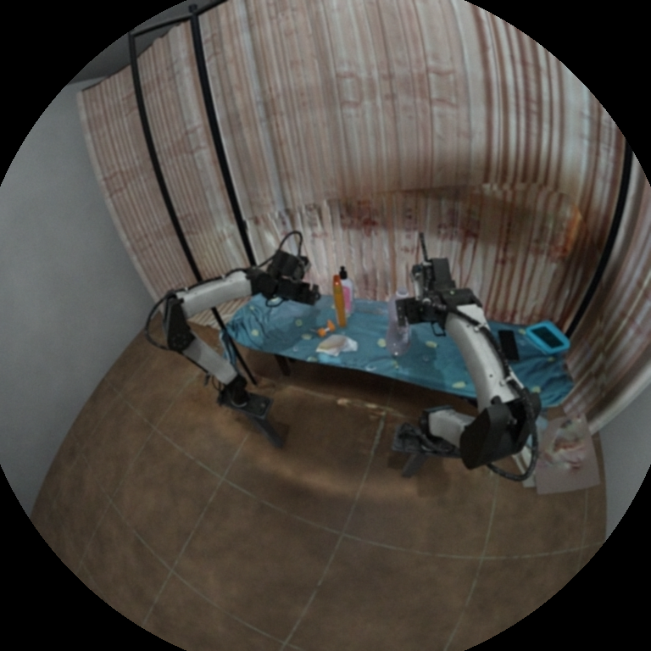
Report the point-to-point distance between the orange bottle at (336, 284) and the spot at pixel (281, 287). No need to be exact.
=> About 11 in apart.
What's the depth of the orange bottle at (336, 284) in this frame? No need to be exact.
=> Its depth is about 34 in.
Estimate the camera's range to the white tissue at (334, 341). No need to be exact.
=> Approximately 37 in.
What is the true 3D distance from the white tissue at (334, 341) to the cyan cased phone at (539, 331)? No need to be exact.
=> Straight line: 35 in.
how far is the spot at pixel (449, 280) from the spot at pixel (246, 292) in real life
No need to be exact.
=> Somewhere around 18 in.
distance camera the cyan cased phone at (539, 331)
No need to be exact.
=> About 29 in from the camera.
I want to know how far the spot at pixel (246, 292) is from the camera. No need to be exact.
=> The camera is 23 in from the spot at pixel (246, 292).
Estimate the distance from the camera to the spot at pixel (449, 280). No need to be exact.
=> Roughly 17 in.
